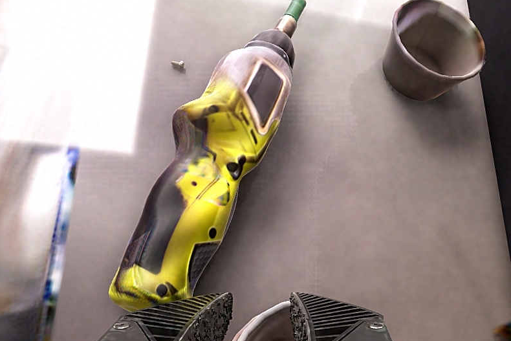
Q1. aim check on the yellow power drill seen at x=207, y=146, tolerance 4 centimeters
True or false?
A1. False.

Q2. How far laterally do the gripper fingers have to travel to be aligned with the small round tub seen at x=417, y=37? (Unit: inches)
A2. Right: 4.8 inches.

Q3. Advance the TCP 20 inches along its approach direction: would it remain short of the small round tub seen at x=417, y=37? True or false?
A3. False.

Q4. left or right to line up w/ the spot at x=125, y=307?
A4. Left.

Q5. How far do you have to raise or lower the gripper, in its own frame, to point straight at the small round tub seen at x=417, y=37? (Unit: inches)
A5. Up: 6.4 inches.

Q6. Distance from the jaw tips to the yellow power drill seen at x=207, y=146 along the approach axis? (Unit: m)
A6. 0.083 meters.

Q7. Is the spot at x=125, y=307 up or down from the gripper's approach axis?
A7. Down.

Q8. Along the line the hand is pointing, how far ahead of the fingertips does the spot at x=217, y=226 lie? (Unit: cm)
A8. 7.5 centimeters.

